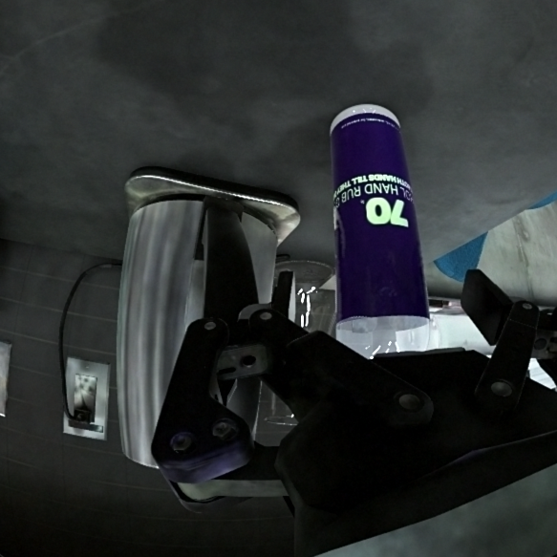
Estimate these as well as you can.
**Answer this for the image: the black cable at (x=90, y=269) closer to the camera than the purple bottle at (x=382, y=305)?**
no

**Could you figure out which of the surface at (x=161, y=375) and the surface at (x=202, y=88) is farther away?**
the surface at (x=161, y=375)

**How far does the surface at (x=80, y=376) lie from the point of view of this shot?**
396 millimeters

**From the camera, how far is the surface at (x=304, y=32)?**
134 millimeters

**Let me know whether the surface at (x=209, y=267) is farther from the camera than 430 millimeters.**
no

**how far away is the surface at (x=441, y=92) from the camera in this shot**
160 millimeters

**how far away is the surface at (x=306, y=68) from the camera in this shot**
158 millimeters

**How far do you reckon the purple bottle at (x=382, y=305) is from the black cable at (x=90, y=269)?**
435 millimeters

